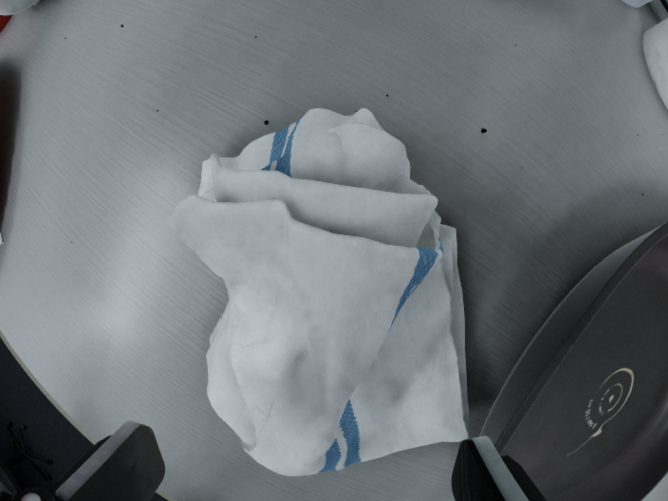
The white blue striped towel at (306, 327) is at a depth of 83 mm.
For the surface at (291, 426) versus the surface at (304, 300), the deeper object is the surface at (291, 426).
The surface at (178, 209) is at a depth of 73 mm.
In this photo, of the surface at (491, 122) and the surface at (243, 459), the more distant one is the surface at (243, 459).
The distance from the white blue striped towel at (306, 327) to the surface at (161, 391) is 173 mm.
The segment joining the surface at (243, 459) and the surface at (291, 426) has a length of 137 mm.
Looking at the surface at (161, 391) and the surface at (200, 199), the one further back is the surface at (161, 391).
